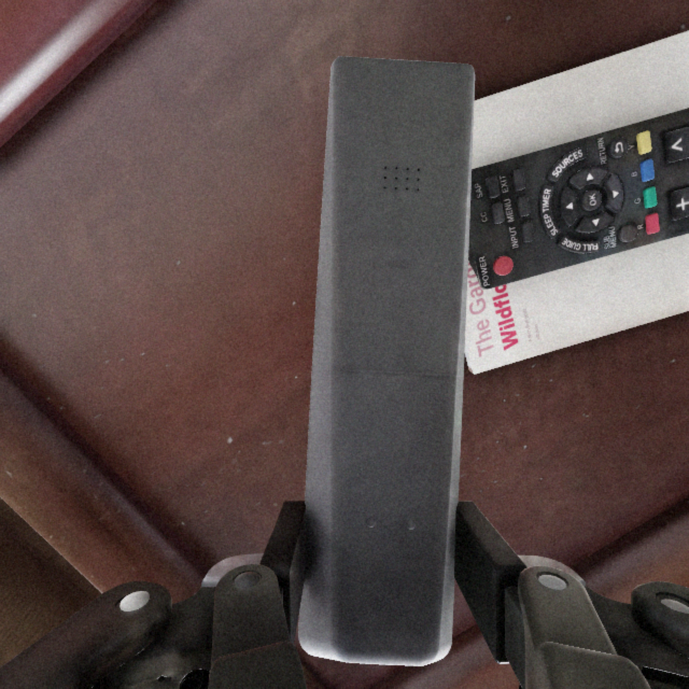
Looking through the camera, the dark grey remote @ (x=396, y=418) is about 9.9 cm away.
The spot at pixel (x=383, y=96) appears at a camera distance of 11.3 cm.
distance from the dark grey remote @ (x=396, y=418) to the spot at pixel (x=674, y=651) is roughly 6.3 cm
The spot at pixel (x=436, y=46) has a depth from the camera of 17.1 cm.
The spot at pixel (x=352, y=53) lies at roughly 17.1 cm from the camera.
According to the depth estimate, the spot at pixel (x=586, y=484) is 21.6 cm from the camera.
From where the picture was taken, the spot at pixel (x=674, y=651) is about 6.3 cm away.
